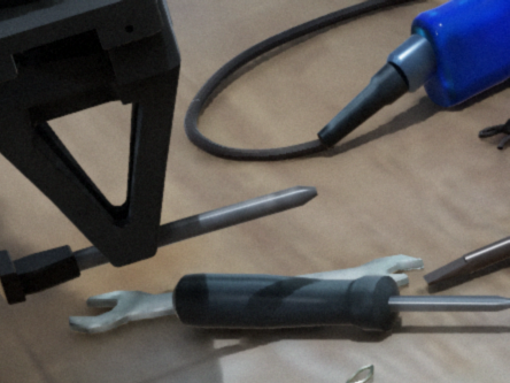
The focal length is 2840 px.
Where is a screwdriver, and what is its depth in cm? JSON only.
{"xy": [248, 295], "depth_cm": 93.6}
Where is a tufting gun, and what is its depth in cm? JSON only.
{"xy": [469, 59], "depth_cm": 106.7}
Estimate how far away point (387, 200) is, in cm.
101.5
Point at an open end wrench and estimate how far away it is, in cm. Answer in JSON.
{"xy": [138, 306], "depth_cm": 98.1}
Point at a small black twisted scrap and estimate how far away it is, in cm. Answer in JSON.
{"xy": [489, 132], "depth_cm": 103.6}
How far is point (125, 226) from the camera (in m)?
0.906
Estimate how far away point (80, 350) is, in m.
0.972
